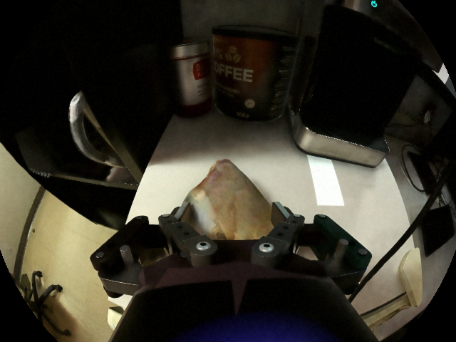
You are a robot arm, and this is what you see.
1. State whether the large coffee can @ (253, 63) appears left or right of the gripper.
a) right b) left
a
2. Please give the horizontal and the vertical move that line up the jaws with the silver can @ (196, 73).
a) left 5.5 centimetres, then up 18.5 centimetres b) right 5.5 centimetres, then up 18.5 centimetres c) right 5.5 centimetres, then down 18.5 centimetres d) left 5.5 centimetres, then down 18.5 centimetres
a
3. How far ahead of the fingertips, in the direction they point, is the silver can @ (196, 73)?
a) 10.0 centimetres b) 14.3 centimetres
a
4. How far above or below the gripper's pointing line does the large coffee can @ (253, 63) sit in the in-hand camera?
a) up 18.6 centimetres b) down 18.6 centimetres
a
